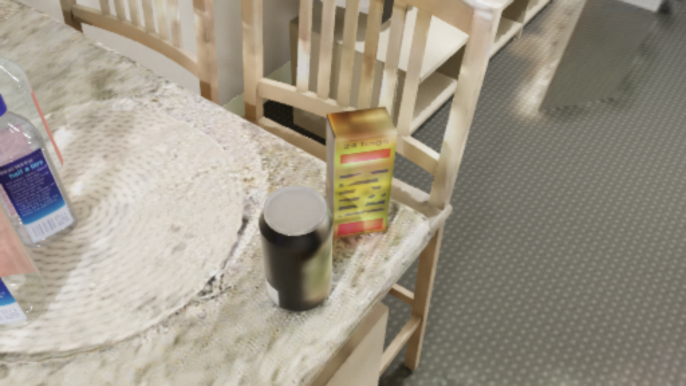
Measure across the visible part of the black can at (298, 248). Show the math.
True size ≈ 6.3 cm
Opposite edges: (261, 248), (331, 248)
Size in the image = 331 − 261 = 70 px
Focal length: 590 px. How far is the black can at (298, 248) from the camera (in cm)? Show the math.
Depth = focal length × true size ÷ size in the image = 590 × 6.3 ÷ 70 = 53.1 cm
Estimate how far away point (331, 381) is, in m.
0.707
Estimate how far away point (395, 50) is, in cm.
99.1
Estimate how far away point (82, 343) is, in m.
0.550
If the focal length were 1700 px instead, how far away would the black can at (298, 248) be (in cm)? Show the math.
Depth = focal length × true size ÷ size in the image = 1700 × 6.3 ÷ 70 = 153.0 cm
